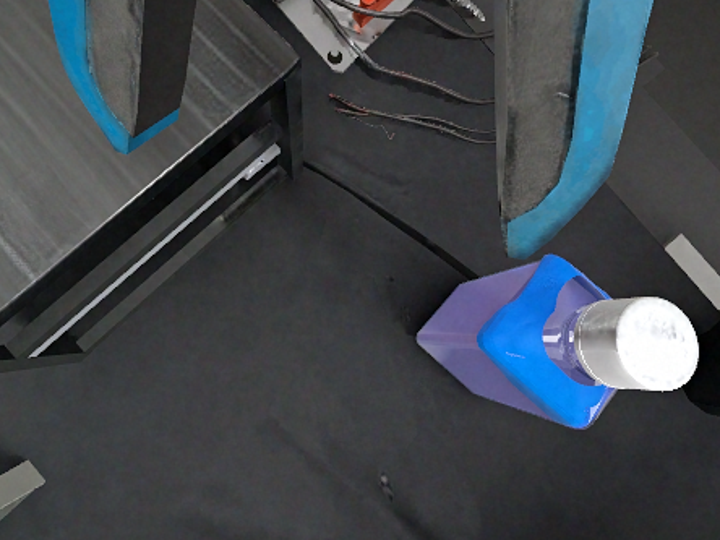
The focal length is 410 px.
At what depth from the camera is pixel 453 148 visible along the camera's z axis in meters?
0.393

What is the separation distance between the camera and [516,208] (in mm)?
97

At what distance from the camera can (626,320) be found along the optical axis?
179mm

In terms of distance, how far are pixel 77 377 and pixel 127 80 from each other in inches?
12.29

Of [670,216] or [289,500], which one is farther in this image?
[670,216]

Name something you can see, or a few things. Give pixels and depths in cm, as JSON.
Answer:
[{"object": "bottle", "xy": [485, 326], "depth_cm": 23.0}]

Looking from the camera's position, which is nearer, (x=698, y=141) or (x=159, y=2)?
(x=159, y=2)

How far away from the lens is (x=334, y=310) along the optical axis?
13.95 inches

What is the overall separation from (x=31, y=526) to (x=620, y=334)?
416 millimetres

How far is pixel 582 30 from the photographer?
0.073 metres

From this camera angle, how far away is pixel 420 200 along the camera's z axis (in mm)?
381

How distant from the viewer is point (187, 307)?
337mm

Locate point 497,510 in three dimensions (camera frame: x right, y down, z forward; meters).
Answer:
(0.111, 0.199, 0.348)

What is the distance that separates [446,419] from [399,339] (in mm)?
77

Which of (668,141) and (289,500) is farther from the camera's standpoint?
(668,141)

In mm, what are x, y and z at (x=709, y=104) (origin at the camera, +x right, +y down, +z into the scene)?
(1049, -499, 1338)

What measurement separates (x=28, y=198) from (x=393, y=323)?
269 millimetres

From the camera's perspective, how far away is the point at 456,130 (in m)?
0.396
